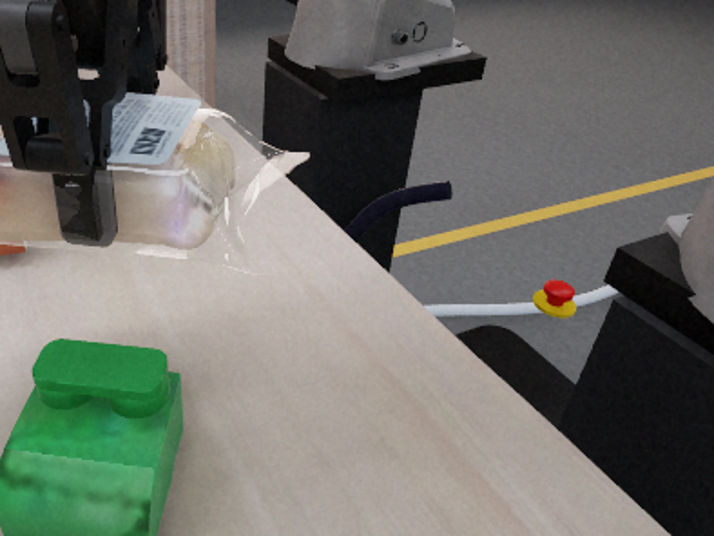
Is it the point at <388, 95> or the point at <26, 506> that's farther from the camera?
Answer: the point at <388, 95>
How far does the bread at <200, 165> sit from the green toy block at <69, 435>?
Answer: around 11.9 centimeters
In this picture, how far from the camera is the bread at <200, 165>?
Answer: around 21.8 centimeters
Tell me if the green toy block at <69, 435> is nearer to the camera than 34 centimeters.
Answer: yes
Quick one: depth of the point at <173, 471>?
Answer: around 26.7 centimeters
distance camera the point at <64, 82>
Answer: around 15.7 centimeters
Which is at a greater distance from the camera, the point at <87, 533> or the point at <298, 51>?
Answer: the point at <298, 51>
